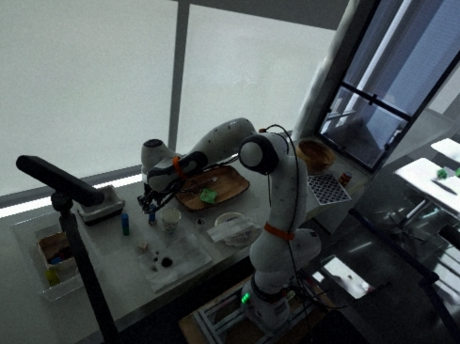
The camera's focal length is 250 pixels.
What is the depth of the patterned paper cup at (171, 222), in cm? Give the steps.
True span ≈ 12.8 cm
Edge pixels: (171, 207), (171, 234)
Span in the image = 234 - 207 = 27 px
Depth = focal length · true span / span in the image = 250 · 12.8 / 27 = 118.5 cm
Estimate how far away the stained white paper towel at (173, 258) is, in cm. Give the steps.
True span ≈ 27.2 cm
Edge pixels: (144, 274), (201, 244)
Span in the image = √((201 - 144)² + (274 - 244)²) = 64 px
Depth = focal length · true span / span in the image = 250 · 27.2 / 64 = 106.2 cm
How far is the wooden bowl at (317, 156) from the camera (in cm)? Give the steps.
True span ≈ 30.0 cm
Edge pixels: (300, 141), (327, 169)
Span in the image = √((327 - 300)² + (169 - 141)²) = 39 px
Depth = focal length · true span / span in the image = 250 · 30.0 / 39 = 192.3 cm
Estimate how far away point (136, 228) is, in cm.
119.1
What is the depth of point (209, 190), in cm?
145.3
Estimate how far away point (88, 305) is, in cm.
90.7
